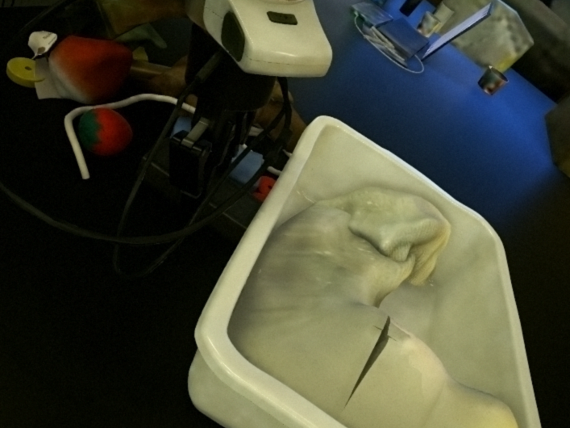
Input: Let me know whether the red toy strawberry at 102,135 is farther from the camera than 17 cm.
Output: yes
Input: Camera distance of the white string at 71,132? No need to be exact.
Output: approx. 40 cm
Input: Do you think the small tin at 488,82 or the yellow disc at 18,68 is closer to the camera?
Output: the yellow disc
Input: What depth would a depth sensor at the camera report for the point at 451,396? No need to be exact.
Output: approx. 33 cm
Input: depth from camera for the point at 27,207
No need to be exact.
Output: approx. 22 cm
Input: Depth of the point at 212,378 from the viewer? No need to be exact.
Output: approx. 28 cm
